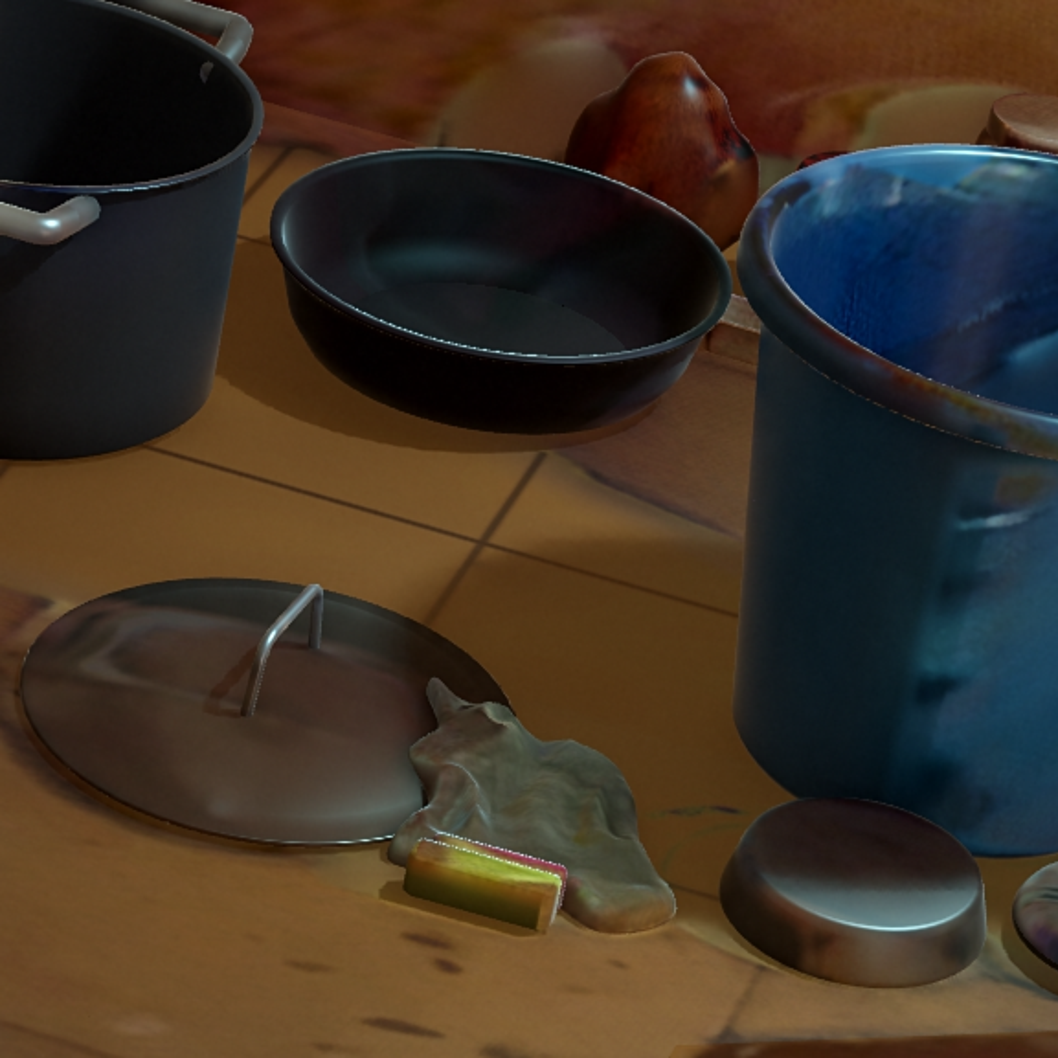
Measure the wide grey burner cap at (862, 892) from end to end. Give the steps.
Physical size ≈ 12.6 cm
Opposite edges: (718, 892), (984, 892)
Size in pixels = 984 - 718 = 266 px
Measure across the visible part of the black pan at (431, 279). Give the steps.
Physical size ≈ 24.1 cm
Opposite edges: (271, 247), (704, 334)
Size in pixels = √((704 - 271)² + (334 - 247)²) = 442 px
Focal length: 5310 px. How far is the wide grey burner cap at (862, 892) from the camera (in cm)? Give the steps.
Depth = focal length · physical size / size in pixels = 5310 · 12.6 / 266 = 251.5 cm
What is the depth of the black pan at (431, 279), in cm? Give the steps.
Depth = focal length · physical size / size in pixels = 5310 · 24.1 / 442 = 289.5 cm
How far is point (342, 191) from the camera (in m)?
3.022
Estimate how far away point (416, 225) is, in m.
3.062
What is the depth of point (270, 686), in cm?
259.5
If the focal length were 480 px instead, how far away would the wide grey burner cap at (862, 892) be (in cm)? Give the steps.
Depth = focal length · physical size / size in pixels = 480 · 12.6 / 266 = 22.7 cm
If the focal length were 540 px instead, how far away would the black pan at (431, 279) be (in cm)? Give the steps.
Depth = focal length · physical size / size in pixels = 540 · 24.1 / 442 = 29.4 cm
